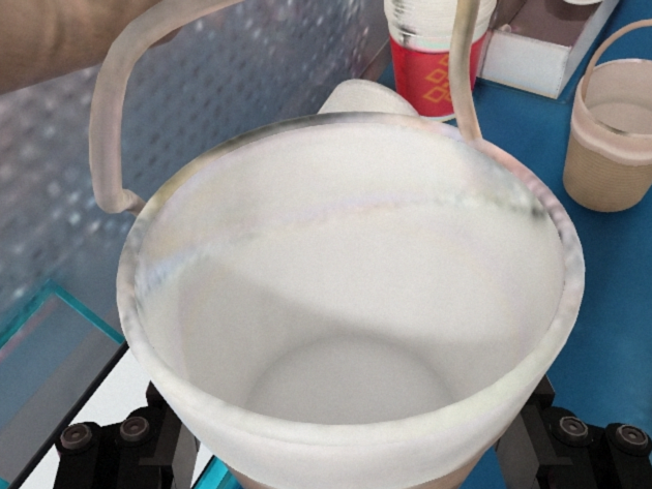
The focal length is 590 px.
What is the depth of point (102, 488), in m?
0.108
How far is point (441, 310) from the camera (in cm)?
13.2
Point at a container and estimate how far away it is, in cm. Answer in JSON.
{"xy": [313, 296], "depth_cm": 14.0}
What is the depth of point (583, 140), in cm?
34.3
